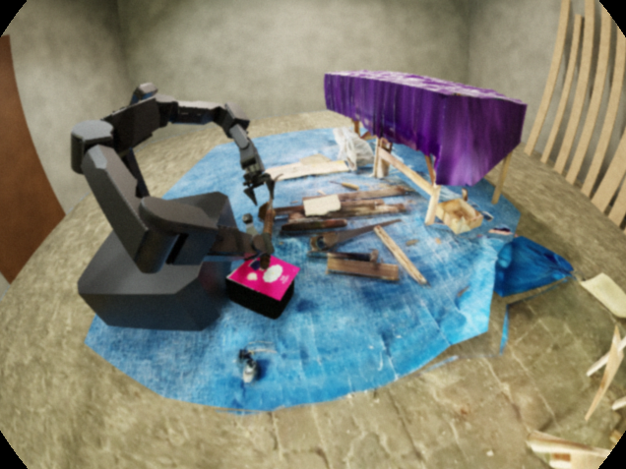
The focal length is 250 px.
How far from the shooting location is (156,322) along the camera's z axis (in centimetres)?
74.9

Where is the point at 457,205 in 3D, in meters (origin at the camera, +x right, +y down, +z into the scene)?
(0.805, -0.164, 1.260)

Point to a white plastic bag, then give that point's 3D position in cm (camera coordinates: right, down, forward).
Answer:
[357,153], at (30.9, -55.7, 168.2)

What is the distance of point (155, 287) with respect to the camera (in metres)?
0.670

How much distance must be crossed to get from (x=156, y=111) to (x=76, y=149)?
371 mm

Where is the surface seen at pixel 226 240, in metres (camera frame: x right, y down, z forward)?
(-0.198, 0.014, 0.564)

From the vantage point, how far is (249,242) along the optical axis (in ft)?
2.169

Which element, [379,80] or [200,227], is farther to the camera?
[379,80]

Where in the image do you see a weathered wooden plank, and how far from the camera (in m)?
(361,205), 1.275 m

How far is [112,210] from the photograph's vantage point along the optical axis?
14.05 inches

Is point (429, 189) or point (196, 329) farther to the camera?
point (429, 189)

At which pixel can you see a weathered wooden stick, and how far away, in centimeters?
[399,254], 101.6 centimeters

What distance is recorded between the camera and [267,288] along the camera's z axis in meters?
0.840

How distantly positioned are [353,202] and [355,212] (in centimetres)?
6.5

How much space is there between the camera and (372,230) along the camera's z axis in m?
1.177

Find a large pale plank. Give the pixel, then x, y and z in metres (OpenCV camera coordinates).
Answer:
(341, 167), at (0.195, -0.466, 1.725)

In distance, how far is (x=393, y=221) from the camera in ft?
4.013

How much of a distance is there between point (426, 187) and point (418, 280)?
46.7cm

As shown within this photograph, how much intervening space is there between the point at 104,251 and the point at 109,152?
64.9cm

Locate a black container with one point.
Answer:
(232, 291)

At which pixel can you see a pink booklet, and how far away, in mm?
(271, 281), 867 mm

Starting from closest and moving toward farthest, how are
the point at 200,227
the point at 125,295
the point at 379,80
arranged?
the point at 200,227
the point at 125,295
the point at 379,80

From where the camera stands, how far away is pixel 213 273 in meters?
0.821
